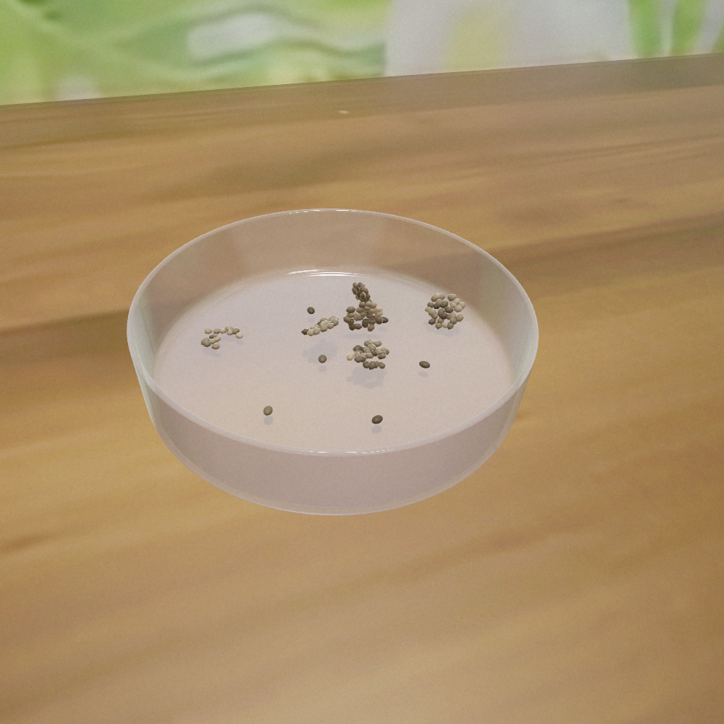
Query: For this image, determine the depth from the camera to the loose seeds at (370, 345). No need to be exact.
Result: 6 inches.
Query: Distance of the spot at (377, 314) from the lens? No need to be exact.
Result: 6 inches.
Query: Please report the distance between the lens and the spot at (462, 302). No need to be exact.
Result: 6 inches.
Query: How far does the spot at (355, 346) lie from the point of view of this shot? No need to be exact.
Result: 6 inches.
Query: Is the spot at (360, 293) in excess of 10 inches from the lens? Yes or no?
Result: No.
